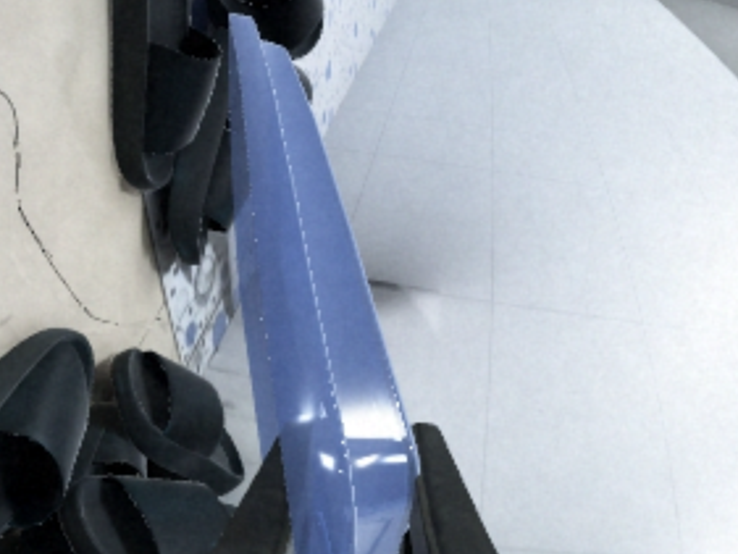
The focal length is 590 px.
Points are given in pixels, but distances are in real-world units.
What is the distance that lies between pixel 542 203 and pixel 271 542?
1.12 metres

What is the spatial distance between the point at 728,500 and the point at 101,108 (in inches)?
32.53

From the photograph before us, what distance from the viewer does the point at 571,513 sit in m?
0.63

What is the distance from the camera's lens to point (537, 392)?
2.513ft

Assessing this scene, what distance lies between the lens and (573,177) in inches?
47.13

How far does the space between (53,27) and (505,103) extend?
1300 mm

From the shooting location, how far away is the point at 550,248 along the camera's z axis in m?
1.01

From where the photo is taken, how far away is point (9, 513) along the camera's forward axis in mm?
319

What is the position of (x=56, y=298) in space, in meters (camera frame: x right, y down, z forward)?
(-0.234, 0.019, 0.399)

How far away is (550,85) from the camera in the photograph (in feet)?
5.21

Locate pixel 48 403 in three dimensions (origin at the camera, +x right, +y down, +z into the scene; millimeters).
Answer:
(-199, 82, 325)

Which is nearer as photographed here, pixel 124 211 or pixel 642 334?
pixel 124 211

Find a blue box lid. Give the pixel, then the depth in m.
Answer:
(300,345), 0.082 m

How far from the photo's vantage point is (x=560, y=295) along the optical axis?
0.91 m

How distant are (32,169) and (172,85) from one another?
0.13 metres

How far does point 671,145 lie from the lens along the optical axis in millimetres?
1358
